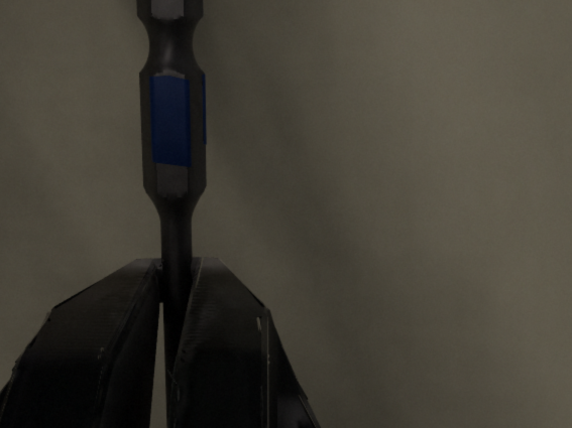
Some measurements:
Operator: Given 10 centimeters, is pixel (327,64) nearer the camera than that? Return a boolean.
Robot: false
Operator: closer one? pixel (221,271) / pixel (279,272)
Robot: Depth-wise, of pixel (221,271) and pixel (279,272), the nearer is pixel (221,271).
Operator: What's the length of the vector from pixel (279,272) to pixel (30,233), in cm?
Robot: In the real scene, pixel (279,272) and pixel (30,233) are separated by 5.5 centimeters, point to point.
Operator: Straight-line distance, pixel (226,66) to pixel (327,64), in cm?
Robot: The Euclidean distance from pixel (226,66) to pixel (327,64) measures 2.3 centimeters.
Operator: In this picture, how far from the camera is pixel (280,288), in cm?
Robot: The z-distance from the camera to pixel (280,288) is 19.5 centimeters.
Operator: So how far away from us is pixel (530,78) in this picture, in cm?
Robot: In camera coordinates, pixel (530,78) has a depth of 20.3 centimeters.
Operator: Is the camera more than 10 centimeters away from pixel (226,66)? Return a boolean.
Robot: true
